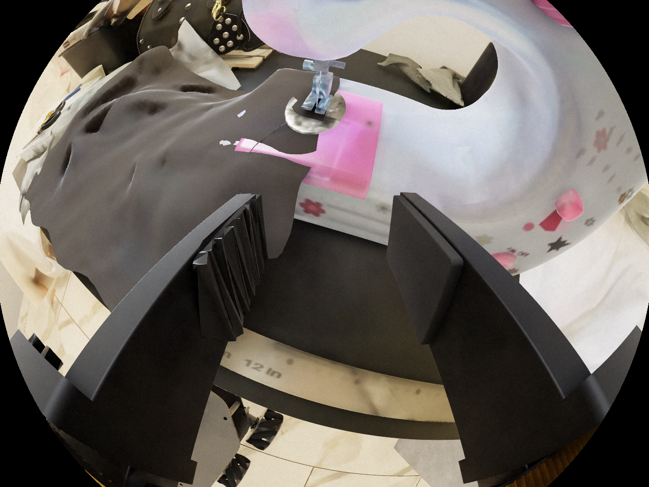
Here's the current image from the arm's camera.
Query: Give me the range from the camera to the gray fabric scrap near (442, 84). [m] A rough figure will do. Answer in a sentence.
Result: The gray fabric scrap near (442, 84) sits 0.27 m from the camera.
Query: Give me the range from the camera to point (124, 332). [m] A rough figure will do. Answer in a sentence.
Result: Point (124, 332) sits 0.02 m from the camera.
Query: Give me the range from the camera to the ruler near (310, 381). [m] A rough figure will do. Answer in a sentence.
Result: The ruler near (310, 381) sits 0.15 m from the camera.
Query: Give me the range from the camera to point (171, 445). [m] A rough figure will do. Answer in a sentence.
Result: Point (171, 445) sits 0.02 m from the camera.
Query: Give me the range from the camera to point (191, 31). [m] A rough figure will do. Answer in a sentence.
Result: Point (191, 31) sits 0.20 m from the camera.
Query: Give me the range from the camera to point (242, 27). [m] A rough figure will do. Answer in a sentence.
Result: Point (242, 27) sits 0.20 m from the camera.
